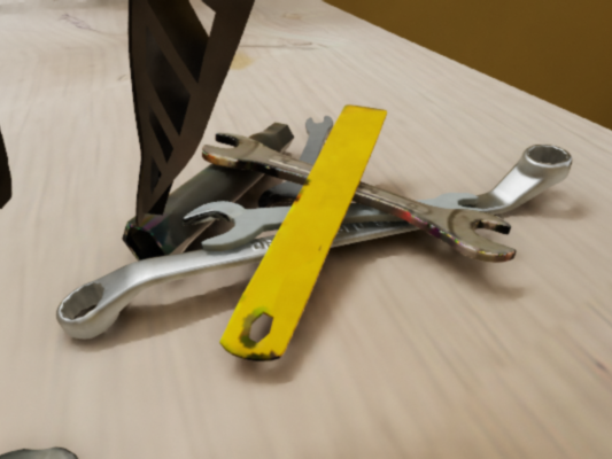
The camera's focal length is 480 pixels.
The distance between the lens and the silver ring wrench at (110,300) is 7.0in.
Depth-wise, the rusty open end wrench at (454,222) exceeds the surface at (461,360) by 1.4in.
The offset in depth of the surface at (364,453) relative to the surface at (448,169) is -5.2in.
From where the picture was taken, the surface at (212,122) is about 13.1in away.
